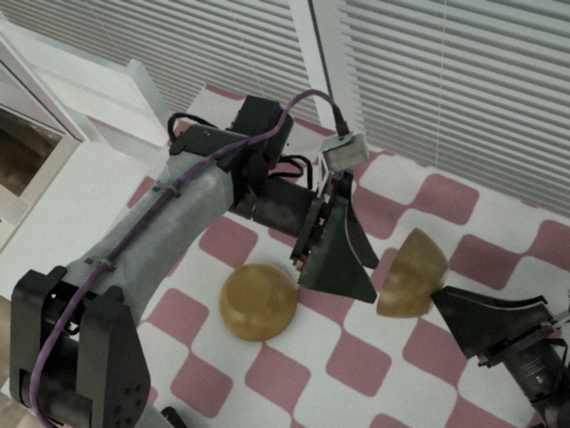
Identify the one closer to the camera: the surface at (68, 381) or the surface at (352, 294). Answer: the surface at (68, 381)
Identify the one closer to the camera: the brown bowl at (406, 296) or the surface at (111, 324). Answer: the surface at (111, 324)
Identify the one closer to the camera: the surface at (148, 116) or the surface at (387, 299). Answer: the surface at (387, 299)
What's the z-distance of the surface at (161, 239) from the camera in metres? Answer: 0.506 m
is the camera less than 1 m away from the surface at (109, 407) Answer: yes
